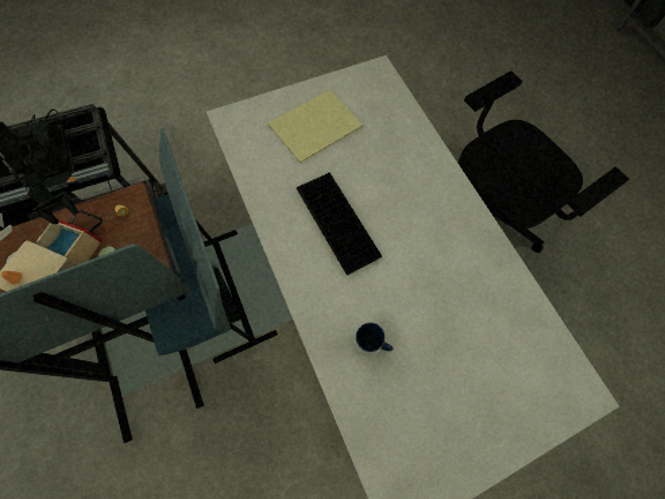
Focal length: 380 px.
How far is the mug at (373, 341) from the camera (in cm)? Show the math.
Real span ≈ 9.2 cm
Endpoints: (369, 322), (376, 354)
Apparent span = √((376 − 369)² + (354 − 322)²) = 33 px
Depth = focal length × real span / apparent span = 380 × 9.2 / 33 = 105.9 cm
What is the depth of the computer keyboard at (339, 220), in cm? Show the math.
Real span ≈ 12.3 cm
Endpoints: (322, 231), (354, 213)
Apparent span = √((354 − 322)² + (231 − 213)²) = 37 px
Depth = focal length × real span / apparent span = 380 × 12.3 / 37 = 126.3 cm
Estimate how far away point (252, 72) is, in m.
2.443
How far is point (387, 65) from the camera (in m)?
1.558
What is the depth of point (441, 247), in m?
1.266
